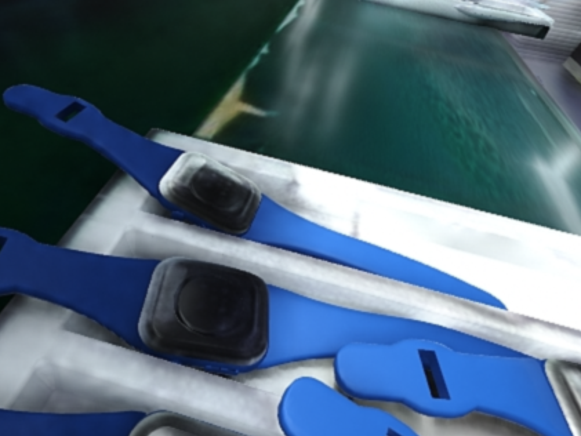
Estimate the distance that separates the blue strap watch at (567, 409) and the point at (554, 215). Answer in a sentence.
It comes to 16.5 cm.

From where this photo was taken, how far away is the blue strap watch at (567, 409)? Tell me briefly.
Depth: 14.3 cm.

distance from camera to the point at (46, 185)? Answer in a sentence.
It's 18.2 cm away.

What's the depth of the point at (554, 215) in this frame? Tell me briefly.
Somewhere near 27.1 cm.

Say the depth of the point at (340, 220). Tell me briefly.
Approximately 19.8 cm.

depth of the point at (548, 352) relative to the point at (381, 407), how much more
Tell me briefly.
2.2 cm farther.

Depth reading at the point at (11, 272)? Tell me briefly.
Close to 10.4 cm.

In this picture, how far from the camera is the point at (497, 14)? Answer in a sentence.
I'd say 61.1 cm.

